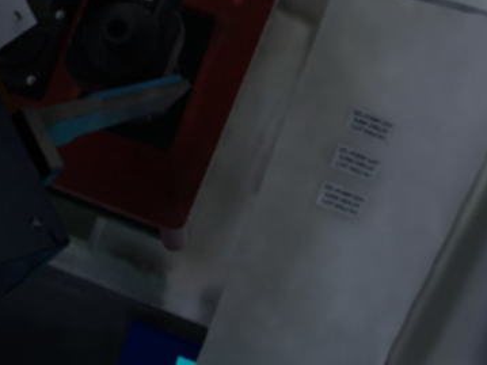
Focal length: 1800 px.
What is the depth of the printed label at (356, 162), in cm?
90.0
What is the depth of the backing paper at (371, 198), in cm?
87.2
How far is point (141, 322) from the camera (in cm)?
87.9
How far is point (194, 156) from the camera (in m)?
0.761
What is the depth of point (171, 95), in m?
0.692
